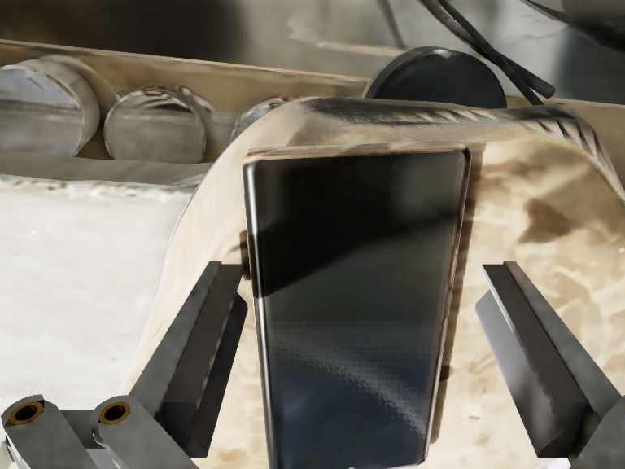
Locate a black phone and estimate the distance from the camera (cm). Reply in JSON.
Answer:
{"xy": [331, 387], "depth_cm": 19.9}

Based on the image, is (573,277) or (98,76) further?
(98,76)

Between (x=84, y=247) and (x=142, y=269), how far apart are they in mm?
29

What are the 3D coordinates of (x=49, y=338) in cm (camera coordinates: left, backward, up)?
(14.3, -26.5, -5.6)

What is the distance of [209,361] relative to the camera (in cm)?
12.1

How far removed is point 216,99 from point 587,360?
0.358 metres

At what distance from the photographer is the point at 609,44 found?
757 mm

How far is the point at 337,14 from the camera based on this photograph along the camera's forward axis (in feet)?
2.292

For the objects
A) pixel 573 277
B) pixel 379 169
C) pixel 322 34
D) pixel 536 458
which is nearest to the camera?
pixel 379 169

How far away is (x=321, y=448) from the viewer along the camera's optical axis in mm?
216

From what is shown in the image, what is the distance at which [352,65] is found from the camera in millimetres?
734

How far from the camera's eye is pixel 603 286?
204 millimetres

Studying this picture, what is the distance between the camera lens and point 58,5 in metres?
0.662

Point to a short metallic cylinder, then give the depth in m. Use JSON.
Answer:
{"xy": [59, 113], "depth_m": 0.358}

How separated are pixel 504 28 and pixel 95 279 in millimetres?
724

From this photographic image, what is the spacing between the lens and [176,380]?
0.116 m

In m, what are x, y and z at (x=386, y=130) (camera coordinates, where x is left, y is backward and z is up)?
(-0.027, -0.172, 0.038)

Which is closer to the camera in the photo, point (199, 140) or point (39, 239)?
point (39, 239)

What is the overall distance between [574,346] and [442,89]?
302mm
